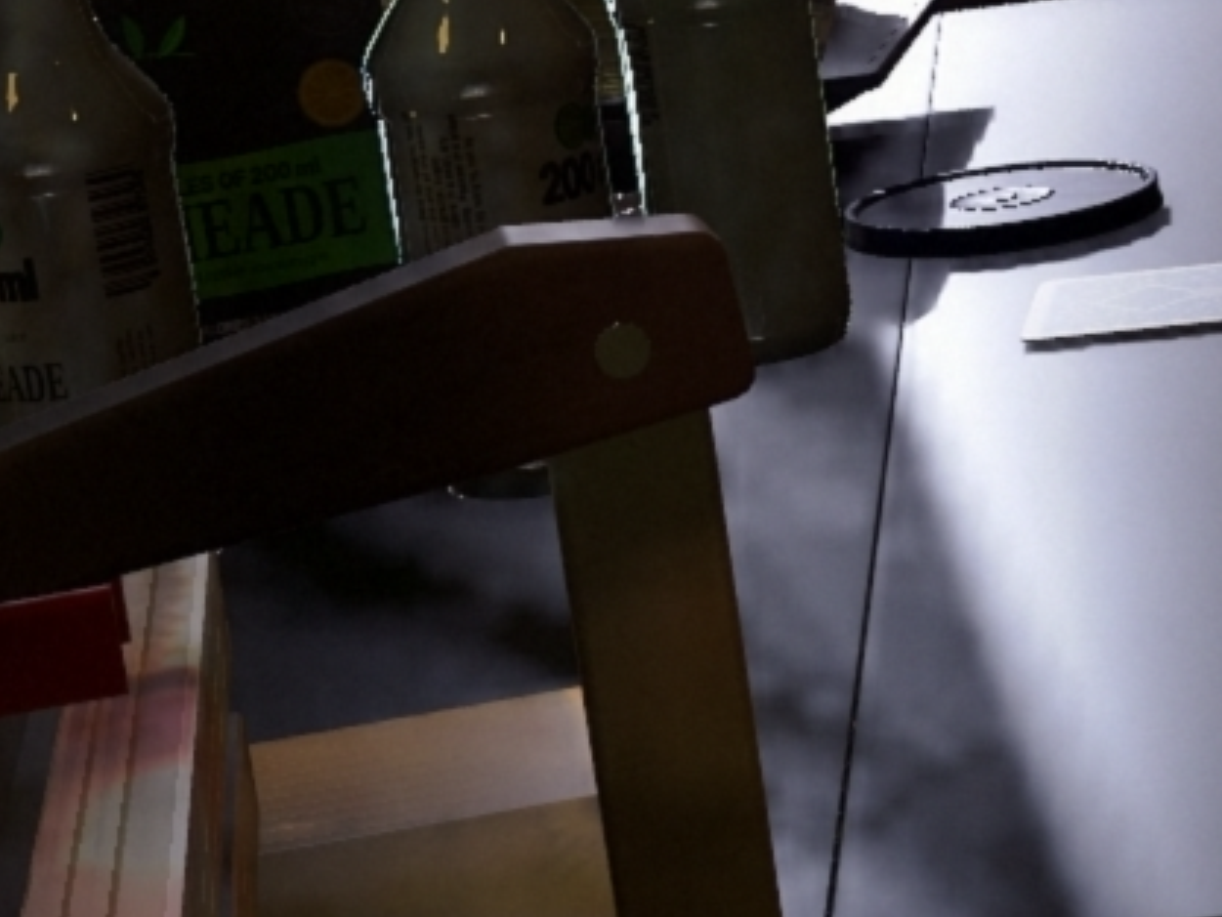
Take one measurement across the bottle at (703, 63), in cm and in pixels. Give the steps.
True size ≈ 4.7 cm
Endpoints: (624, 75), (817, 46)
Size in the image = √((817 - 624)² + (75 - 46)²) = 195 px
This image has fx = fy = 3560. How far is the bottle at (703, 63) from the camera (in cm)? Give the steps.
Depth = focal length × true size / size in the image = 3560 × 4.7 / 195 = 85.8 cm
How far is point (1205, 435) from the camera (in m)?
0.75
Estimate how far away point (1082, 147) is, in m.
1.10
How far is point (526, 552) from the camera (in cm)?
72.8
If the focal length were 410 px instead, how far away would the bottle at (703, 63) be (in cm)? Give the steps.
Depth = focal length × true size / size in the image = 410 × 4.7 / 195 = 9.9 cm
